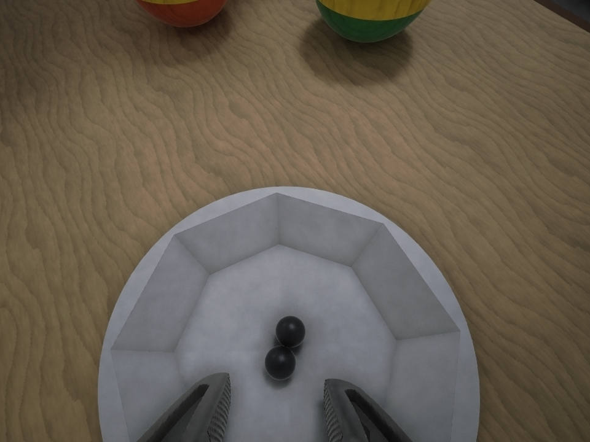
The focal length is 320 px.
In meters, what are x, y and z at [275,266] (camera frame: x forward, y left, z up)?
(0.117, 0.008, -0.017)

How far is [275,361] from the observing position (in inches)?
3.78

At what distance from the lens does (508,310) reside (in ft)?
0.394

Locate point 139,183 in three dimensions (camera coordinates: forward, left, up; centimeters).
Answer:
(14.0, 7.1, 1.7)

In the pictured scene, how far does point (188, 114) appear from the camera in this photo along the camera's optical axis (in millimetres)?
160

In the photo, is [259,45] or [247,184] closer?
[247,184]

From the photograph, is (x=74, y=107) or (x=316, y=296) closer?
(x=316, y=296)

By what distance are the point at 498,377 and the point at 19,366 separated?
0.163 metres

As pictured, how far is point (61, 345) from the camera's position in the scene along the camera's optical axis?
0.353ft

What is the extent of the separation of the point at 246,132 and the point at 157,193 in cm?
5.2

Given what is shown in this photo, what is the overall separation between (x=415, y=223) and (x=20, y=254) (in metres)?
0.162

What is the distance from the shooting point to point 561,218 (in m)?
0.138

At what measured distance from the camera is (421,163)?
0.491ft

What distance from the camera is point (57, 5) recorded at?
0.664ft

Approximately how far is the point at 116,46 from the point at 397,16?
6.25 inches

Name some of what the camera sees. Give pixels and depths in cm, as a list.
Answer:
- black ball (283, 358): 9.6 cm

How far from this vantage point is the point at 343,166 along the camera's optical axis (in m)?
0.148
